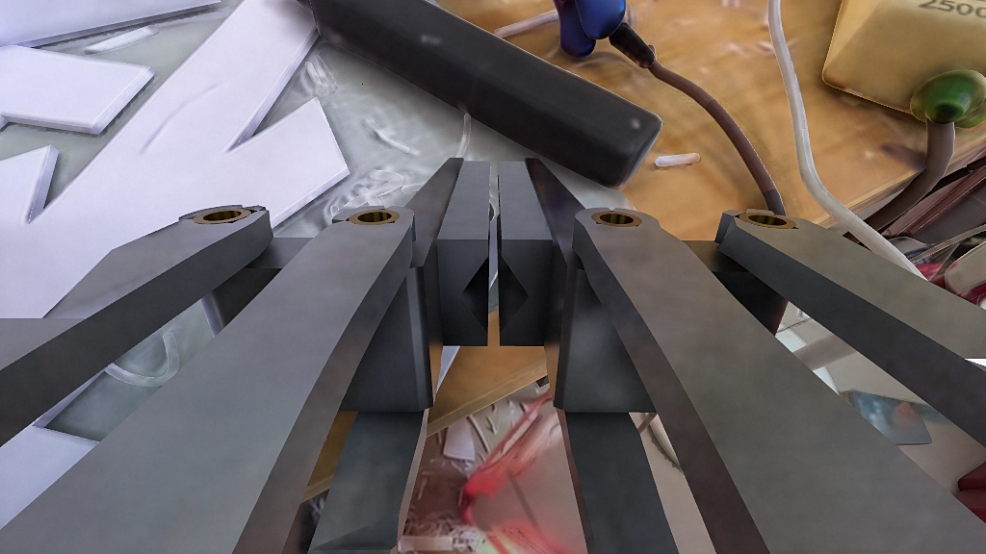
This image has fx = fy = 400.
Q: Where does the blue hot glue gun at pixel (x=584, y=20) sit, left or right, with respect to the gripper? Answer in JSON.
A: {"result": "right"}
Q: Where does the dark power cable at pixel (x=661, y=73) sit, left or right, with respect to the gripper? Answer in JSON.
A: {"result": "right"}
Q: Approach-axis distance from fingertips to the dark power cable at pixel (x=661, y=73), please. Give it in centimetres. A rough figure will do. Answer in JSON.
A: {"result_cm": 6}
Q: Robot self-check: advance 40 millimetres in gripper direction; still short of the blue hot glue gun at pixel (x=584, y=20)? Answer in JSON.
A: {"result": true}
